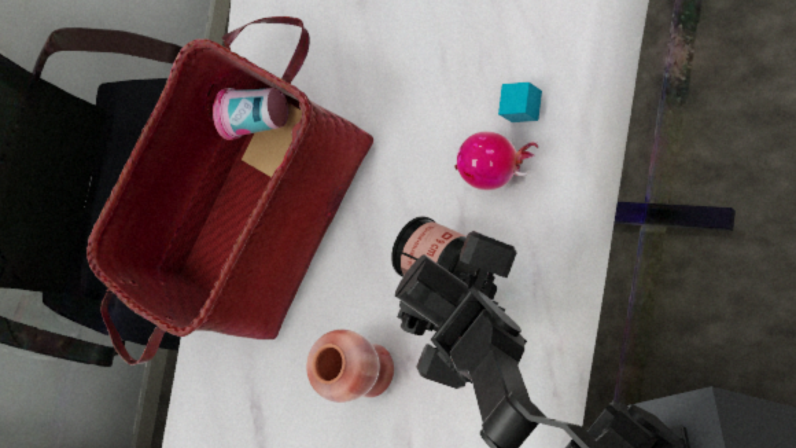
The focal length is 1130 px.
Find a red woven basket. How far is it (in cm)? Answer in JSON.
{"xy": [162, 253], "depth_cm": 169.5}
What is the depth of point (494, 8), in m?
1.563
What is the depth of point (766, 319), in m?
2.041
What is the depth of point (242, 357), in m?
1.659
